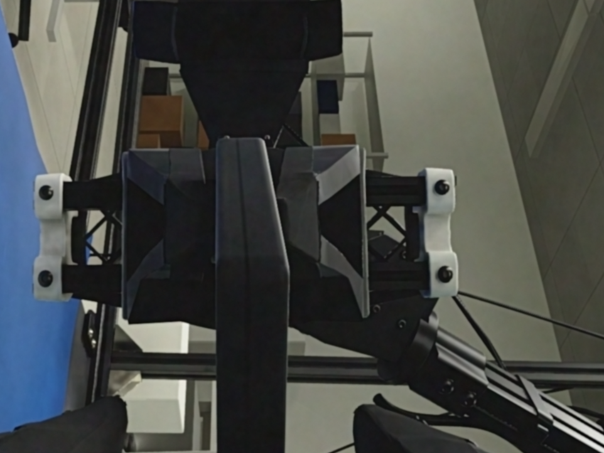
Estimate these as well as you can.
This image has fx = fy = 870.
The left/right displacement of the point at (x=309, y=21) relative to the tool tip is 26 millimetres to the right.
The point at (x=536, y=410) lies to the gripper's right.
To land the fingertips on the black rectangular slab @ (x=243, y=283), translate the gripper 0 millimetres to the right, 24 millimetres up and 11 millimetres forward.
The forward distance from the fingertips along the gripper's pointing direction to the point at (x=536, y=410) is 261 millimetres.
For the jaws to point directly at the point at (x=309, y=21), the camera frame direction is up.
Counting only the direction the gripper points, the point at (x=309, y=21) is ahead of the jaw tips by 237 millimetres.
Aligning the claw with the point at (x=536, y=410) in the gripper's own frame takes 154 millimetres to the right and 167 millimetres down.
